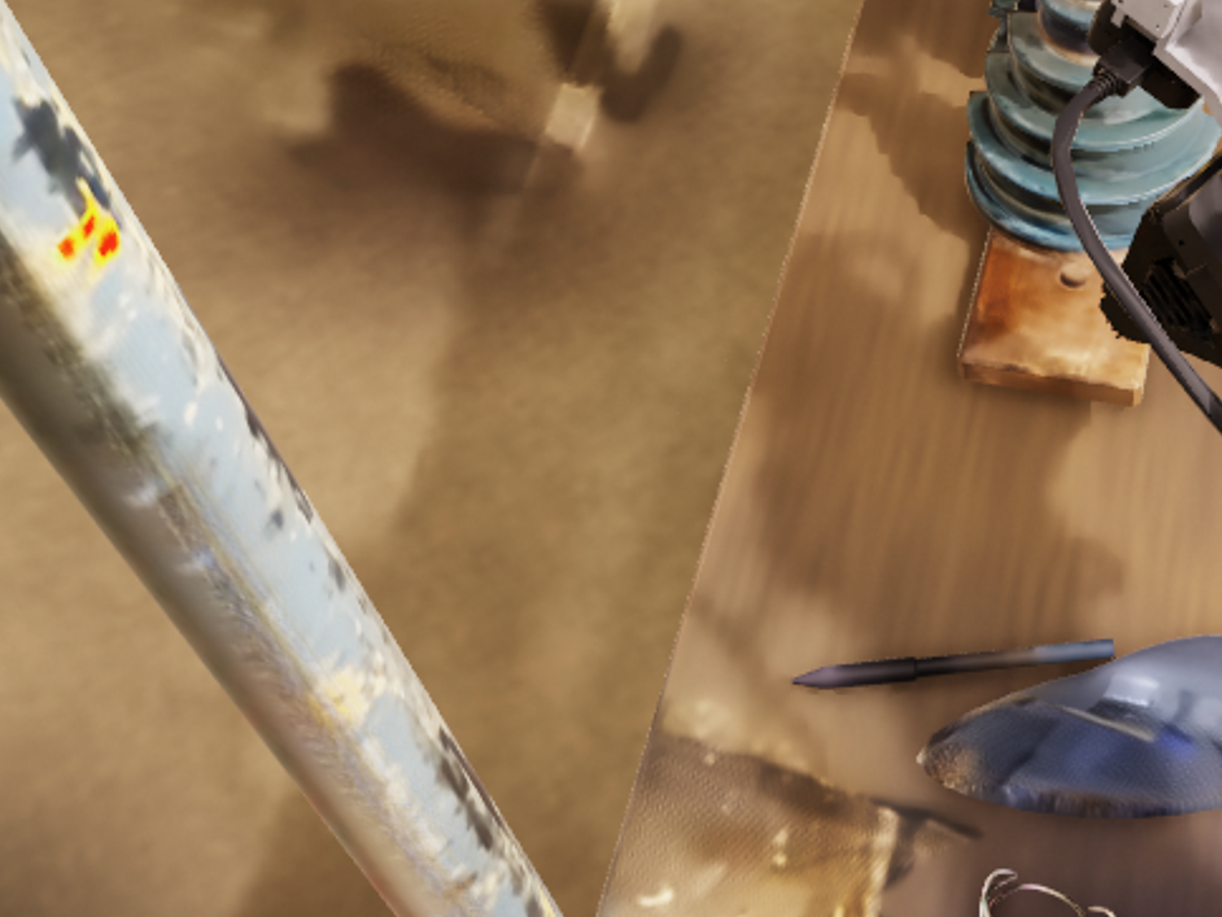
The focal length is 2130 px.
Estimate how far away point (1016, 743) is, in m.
0.799
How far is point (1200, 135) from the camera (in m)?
0.923
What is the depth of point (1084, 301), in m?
0.919
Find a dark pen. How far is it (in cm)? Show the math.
Location: (877, 668)
Endpoints: (793, 680), (1112, 648)
Span in the image = sqrt((1112 - 793)^2 + (680 - 648)^2) = 321 px
True span ≈ 12.4 cm
Depth = focal length * true span / span in the image = 2130 * 12.4 / 321 = 82.3 cm
